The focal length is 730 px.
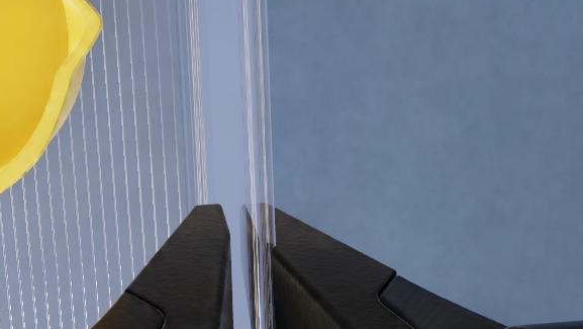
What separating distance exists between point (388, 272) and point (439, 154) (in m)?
0.162

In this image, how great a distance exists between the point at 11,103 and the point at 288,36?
90 millimetres

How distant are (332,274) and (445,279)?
172mm

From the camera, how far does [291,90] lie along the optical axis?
23.0 cm

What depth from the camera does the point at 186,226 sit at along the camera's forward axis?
0.322 feet

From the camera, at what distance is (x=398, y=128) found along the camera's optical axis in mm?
235

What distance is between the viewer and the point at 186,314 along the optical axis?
0.070m

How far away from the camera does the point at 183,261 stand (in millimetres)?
85

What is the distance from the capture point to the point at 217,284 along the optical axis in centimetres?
7.8

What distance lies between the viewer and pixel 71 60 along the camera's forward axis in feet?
0.441

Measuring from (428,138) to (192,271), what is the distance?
16.5 centimetres

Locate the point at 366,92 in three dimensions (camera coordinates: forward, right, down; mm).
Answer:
(232, 23, -22)

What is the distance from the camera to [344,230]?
0.239m

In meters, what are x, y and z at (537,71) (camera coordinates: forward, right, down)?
(0.236, 0.074, -0.029)

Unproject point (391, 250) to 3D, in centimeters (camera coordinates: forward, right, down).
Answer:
(24.1, 3.1, 2.8)

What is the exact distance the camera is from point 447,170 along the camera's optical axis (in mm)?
238
